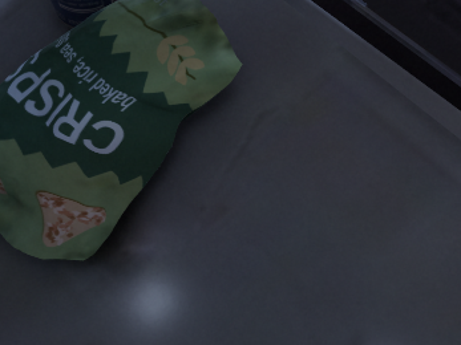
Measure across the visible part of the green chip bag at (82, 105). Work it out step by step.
Actual span: about 12.4 cm
Opposite edges: (47, 45), (136, 195)
Span in pixels = sqrt((136 - 47)^2 + (195 - 45)^2) = 174 px
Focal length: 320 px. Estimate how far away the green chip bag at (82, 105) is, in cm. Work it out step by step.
Distance = focal length * actual span / span in pixels = 320 * 12.4 / 174 = 22.8 cm
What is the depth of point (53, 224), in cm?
22.6
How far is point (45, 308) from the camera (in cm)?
23.2
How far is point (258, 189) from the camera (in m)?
0.27
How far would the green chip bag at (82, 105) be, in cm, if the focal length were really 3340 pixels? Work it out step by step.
Distance = focal length * actual span / span in pixels = 3340 * 12.4 / 174 = 238.0 cm
